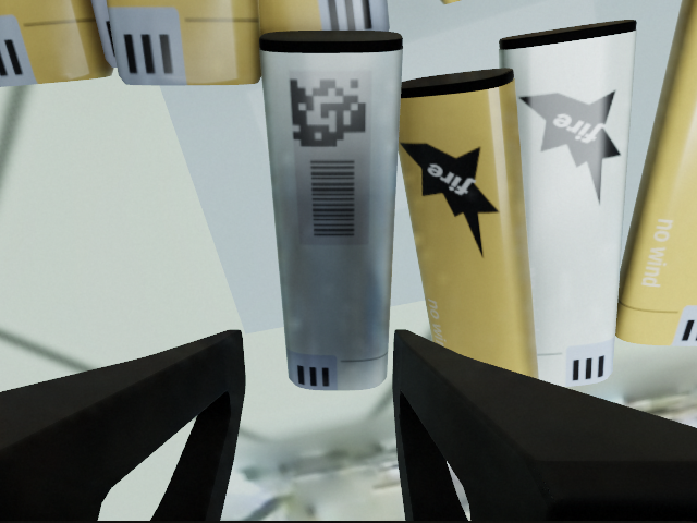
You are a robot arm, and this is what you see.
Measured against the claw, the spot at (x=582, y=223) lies right.
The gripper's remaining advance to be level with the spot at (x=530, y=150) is 1 cm.
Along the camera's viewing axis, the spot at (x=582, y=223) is 11 cm out.
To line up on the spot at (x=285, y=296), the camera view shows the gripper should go up.
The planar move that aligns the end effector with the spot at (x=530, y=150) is 4 cm right and 4 cm up.
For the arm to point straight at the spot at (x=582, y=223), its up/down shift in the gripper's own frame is 3 cm up.
